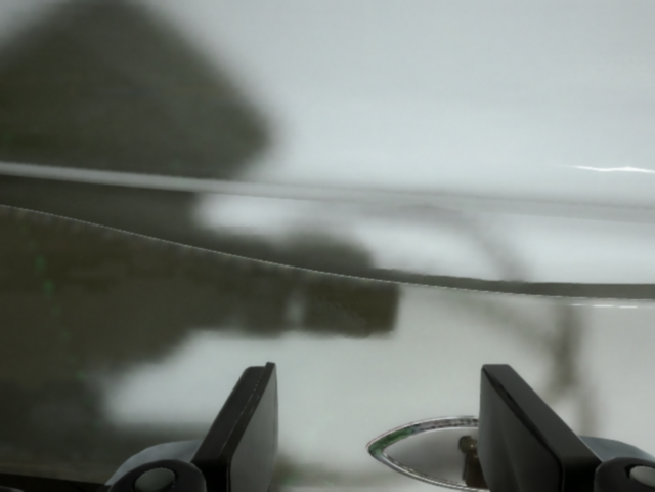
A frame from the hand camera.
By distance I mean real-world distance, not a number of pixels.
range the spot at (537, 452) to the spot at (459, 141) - 94 millimetres.
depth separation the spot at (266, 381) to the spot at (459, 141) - 48 millimetres.
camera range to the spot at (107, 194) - 181 millimetres.
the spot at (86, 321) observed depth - 175 millimetres.
